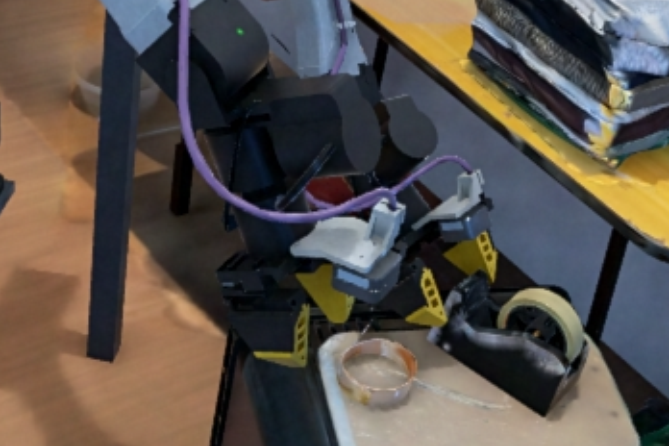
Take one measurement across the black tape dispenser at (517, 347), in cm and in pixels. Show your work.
Real size ≈ 16.5 cm
Opposite edges: (447, 300), (574, 385)
Size in the image = sqrt((574 - 447)^2 + (385 - 300)^2) = 153 px
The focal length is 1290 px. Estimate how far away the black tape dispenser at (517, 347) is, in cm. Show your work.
Depth = focal length * real size / size in the image = 1290 * 16.5 / 153 = 139.1 cm
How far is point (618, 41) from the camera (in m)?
1.405
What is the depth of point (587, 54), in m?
1.451
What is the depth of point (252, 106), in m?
0.929
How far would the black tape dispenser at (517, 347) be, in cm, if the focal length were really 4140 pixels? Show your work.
Depth = focal length * real size / size in the image = 4140 * 16.5 / 153 = 446.5 cm
